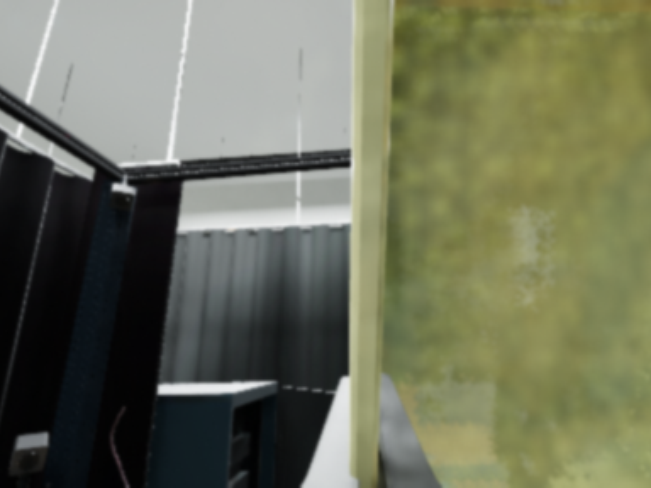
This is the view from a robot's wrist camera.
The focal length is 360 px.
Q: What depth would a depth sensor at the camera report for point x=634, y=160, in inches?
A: 4.8 inches.
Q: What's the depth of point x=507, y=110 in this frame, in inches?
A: 4.6 inches.
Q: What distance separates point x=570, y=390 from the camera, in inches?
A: 5.8 inches.
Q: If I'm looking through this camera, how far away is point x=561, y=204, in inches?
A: 5.0 inches.
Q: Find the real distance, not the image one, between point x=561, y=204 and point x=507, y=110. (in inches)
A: 1.6 inches.
